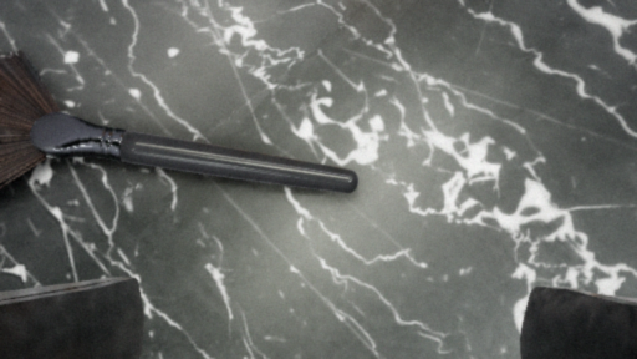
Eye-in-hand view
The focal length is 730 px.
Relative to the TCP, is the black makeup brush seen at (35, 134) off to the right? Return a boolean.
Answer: False
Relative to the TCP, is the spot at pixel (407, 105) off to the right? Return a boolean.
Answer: True
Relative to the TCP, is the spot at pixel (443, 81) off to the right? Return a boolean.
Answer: True
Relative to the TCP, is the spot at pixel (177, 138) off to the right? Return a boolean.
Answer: False
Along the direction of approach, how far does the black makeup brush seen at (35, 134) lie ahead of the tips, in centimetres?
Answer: Roughly 19.3 cm
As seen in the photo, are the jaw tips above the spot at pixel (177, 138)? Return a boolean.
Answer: False
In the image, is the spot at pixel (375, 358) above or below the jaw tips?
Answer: Below
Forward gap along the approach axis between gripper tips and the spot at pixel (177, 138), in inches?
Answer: Roughly 7.6 in
